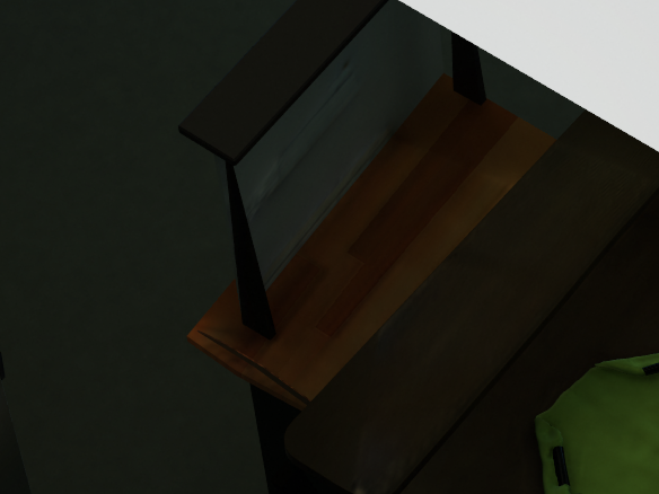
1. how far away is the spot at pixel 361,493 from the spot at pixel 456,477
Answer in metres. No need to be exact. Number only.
0.2
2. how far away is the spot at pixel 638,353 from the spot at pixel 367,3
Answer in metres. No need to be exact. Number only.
0.5
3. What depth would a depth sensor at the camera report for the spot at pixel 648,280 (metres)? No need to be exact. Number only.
4.6
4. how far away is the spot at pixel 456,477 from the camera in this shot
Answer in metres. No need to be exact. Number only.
4.4
